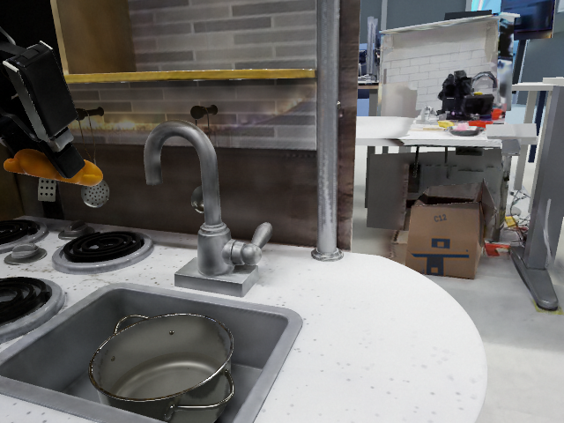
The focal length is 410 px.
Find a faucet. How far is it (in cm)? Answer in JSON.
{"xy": [156, 172], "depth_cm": 49.2}
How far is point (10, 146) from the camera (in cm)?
33.7
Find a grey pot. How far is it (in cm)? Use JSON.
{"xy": [185, 384], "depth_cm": 43.0}
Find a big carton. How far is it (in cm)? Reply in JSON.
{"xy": [455, 248], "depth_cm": 166.7}
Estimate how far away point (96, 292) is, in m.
0.484
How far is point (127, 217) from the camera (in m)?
0.696
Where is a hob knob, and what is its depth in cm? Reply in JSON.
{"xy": [30, 248], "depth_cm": 58.2}
